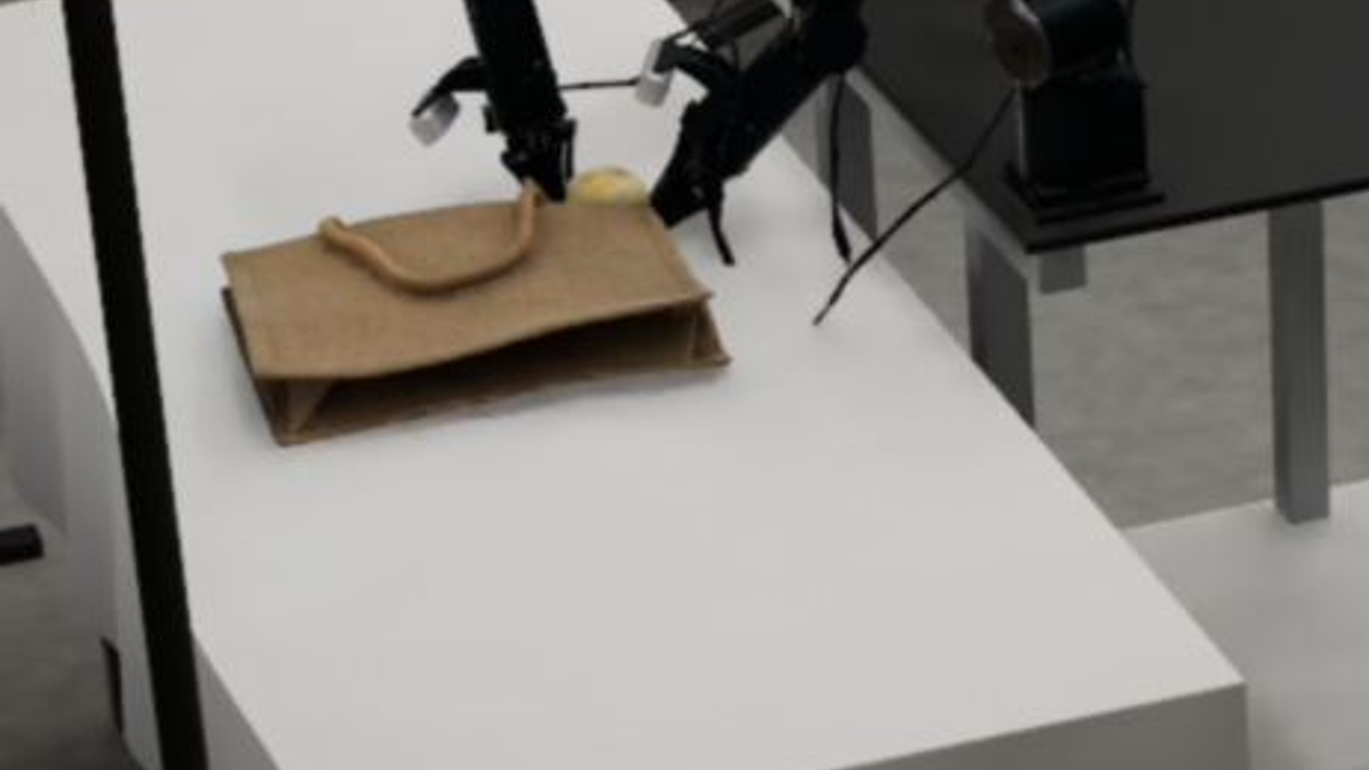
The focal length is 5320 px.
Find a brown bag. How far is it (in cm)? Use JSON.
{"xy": [591, 268], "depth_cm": 420.6}
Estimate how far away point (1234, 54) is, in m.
4.385
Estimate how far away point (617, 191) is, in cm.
438.0
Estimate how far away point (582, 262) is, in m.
4.221
